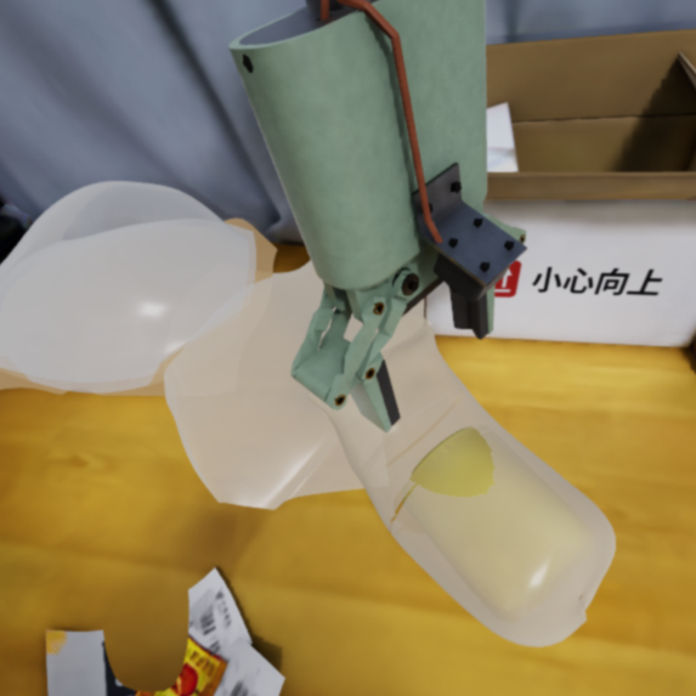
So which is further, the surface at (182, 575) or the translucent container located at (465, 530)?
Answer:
The surface at (182, 575).
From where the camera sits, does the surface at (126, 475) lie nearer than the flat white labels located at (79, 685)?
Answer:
No.
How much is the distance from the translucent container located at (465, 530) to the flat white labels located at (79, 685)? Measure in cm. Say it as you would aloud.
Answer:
Twenty-five centimetres.
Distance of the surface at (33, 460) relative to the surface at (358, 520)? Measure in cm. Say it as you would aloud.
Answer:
Twenty-nine centimetres.
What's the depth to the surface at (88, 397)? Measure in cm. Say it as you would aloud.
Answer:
Forty-five centimetres.
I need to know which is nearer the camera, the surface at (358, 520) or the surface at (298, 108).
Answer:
The surface at (298, 108).
